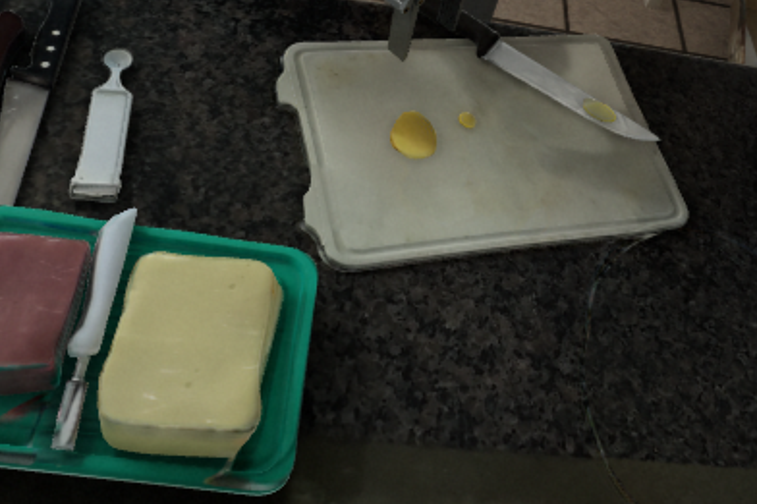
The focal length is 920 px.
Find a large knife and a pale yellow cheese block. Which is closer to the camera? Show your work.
Large knife: pixel (466, 28), depth ≈ 99.6 cm
Pale yellow cheese block: pixel (170, 311), depth ≈ 65.8 cm
Depths: 65.8 < 99.6
Closer to the camera: pale yellow cheese block
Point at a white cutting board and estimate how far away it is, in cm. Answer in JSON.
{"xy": [470, 190], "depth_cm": 87.6}
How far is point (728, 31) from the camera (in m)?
2.654
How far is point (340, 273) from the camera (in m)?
0.794
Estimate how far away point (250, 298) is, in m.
0.681
